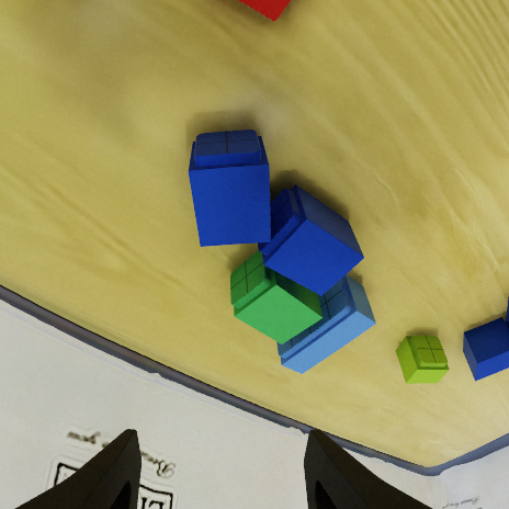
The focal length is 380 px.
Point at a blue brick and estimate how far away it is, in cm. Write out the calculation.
Pixel: (218, 182)
Endpoints: (190, 190), (269, 185)
Size in the image = √((269 − 190)² + (190 − 185)²) = 79 px
Actual size ≈ 3.2 cm
Distance = focal length × actual size / size in the image = 380 × 3.2 / 79 = 15.4 cm
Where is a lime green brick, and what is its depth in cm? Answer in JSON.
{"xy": [416, 352], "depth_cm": 25.1}
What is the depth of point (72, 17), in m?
0.115
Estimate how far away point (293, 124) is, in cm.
15.4
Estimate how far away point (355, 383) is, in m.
0.315
